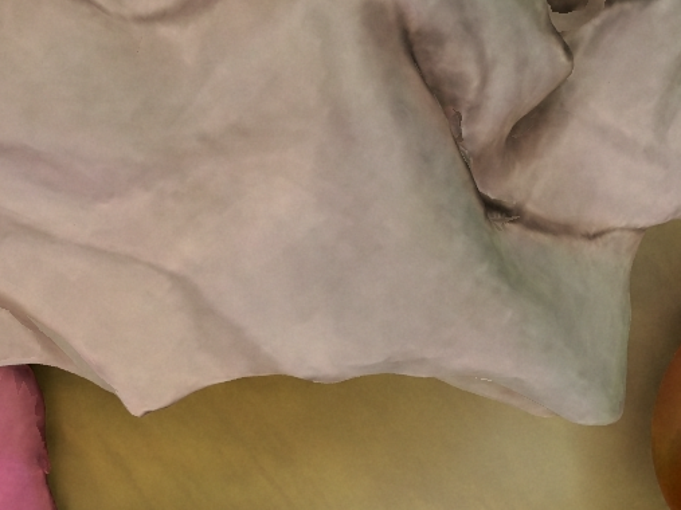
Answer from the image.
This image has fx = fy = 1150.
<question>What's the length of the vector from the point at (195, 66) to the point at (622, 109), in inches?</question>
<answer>4 inches</answer>
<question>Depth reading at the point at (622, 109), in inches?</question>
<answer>10 inches</answer>
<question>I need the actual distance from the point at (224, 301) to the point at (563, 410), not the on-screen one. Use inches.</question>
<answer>3 inches</answer>
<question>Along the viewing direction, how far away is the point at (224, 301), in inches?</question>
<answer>10 inches</answer>
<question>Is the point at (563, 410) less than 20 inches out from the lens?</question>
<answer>yes</answer>
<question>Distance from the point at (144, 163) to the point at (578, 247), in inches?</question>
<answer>4 inches</answer>
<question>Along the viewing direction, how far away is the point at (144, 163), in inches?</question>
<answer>9 inches</answer>
